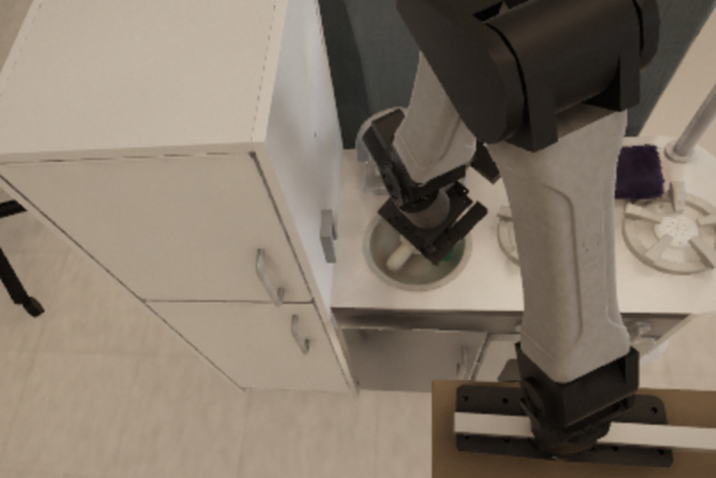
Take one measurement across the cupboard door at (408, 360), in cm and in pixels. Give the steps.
Physical span ≈ 21.8 cm
Edges: (352, 360), (476, 360)
Apparent span = 476 - 352 = 124 px
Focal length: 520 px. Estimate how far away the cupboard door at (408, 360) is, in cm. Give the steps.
Distance from the camera = focal length * physical span / apparent span = 520 * 21.8 / 124 = 91.4 cm
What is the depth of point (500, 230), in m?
0.757
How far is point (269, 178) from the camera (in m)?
0.469
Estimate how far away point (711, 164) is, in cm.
75.6
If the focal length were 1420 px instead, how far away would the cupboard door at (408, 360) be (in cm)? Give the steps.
Distance from the camera = focal length * physical span / apparent span = 1420 * 21.8 / 124 = 249.6 cm
